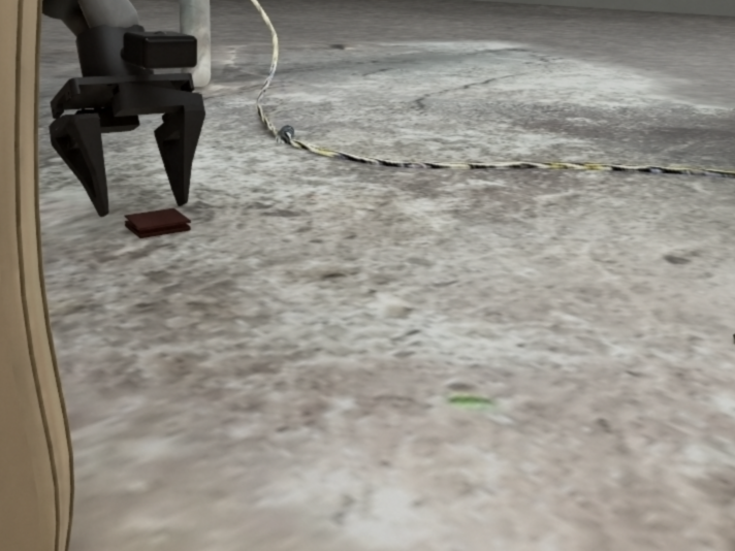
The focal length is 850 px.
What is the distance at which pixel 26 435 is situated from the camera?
0.259 m

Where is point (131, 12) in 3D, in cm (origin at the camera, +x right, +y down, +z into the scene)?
(-18.7, -20.8, 64.3)

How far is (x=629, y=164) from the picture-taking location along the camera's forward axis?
918mm

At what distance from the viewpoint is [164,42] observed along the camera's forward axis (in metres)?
0.570

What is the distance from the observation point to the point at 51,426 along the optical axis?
27.3cm

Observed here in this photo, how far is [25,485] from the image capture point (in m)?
0.265

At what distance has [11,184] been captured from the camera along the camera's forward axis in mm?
236

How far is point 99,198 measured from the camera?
2.073 feet

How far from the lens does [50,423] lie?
0.273m

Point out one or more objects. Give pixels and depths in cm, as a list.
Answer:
- electric cord (282, 137): 99.7 cm
- dark red square block (174, 221): 67.2 cm

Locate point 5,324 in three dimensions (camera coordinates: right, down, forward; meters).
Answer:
(-0.108, 0.014, 0.246)
